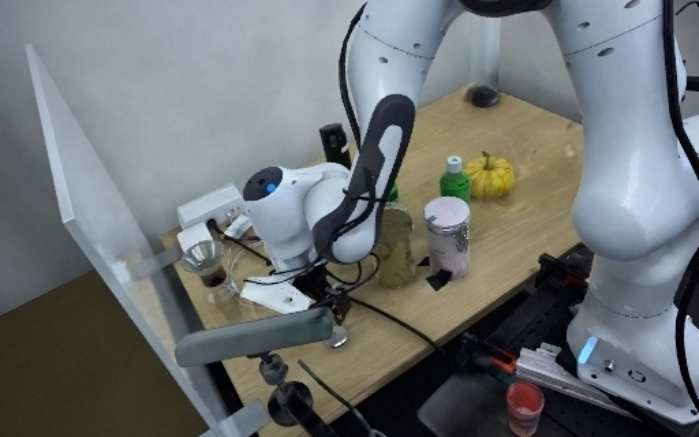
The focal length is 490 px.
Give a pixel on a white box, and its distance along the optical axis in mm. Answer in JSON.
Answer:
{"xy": [204, 204], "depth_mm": 1347}

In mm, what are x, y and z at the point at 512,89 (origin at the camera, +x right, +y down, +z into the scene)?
(544, -430, 1630)

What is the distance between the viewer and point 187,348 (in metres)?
0.529

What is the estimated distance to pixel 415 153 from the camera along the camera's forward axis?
57.37 inches

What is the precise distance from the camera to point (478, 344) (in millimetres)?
893

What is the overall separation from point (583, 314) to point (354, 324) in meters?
0.445

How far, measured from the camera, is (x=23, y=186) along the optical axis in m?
1.200

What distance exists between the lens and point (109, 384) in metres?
1.017

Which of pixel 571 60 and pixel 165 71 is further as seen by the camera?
pixel 165 71

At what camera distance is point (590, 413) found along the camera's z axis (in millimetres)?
789

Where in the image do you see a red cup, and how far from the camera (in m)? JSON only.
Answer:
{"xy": [527, 415], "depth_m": 0.733}

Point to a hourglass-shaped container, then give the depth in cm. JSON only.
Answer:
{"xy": [206, 261], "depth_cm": 92.6}

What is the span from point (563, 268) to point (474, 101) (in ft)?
2.530

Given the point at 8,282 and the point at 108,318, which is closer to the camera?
the point at 108,318

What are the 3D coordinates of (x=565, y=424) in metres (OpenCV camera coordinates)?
(0.347, 0.329, 0.783)

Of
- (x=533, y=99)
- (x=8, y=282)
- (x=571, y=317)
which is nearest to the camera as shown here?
(x=571, y=317)

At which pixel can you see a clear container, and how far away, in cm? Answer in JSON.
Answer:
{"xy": [223, 312], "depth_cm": 92.7}

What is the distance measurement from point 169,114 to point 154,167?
0.516 feet

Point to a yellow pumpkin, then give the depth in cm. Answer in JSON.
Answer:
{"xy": [490, 171], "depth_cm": 122.5}

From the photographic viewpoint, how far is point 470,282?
3.469ft

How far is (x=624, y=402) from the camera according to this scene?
2.433 feet

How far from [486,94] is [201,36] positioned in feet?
2.887

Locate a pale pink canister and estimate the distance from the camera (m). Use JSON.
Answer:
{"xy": [449, 253], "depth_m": 1.009}
